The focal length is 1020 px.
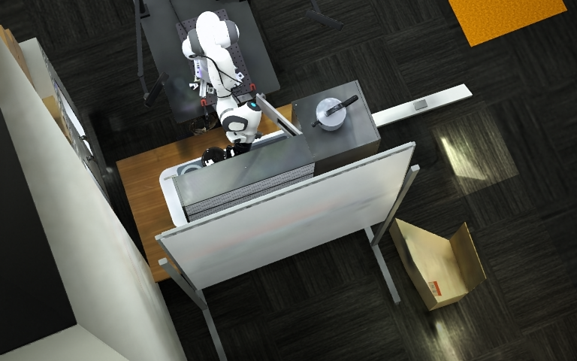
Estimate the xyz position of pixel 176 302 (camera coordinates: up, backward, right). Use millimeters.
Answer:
(-643, -5382, -587)

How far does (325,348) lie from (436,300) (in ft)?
2.12

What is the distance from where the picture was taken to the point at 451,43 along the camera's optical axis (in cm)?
579.8

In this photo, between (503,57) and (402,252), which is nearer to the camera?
(402,252)

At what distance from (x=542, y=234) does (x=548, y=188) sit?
260mm

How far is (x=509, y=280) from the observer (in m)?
5.44

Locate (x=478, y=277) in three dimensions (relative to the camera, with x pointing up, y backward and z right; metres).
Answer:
(-0.462, -4.853, 0.900)

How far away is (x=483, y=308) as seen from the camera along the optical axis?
17.713 feet

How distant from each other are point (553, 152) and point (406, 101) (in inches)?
33.55

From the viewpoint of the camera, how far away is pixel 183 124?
5644 mm

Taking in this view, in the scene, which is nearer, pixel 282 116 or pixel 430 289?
pixel 282 116

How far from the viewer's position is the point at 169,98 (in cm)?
495.1

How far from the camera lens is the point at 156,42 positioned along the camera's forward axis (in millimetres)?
5027

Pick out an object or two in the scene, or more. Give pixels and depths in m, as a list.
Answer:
- carton (433, 286): 5.134 m

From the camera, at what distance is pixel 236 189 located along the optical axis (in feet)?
14.30

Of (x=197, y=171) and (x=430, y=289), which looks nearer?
(x=197, y=171)

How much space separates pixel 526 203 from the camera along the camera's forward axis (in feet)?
18.23

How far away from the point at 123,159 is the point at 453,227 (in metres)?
1.79
